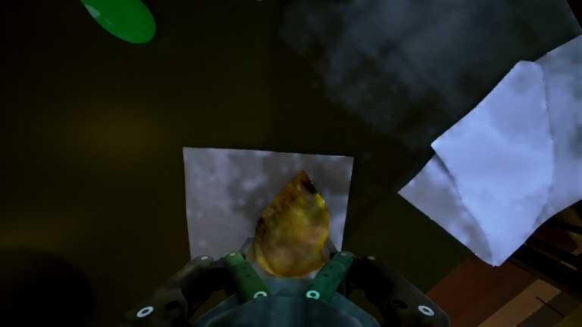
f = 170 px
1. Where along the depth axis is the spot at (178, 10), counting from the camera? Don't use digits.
fourteen centimetres
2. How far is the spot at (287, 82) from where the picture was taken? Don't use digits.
sixteen centimetres
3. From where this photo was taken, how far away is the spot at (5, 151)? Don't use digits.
sixteen centimetres
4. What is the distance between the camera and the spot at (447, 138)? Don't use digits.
eighteen centimetres
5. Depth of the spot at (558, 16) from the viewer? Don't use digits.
seventeen centimetres
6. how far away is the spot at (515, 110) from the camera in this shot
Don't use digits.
eighteen centimetres
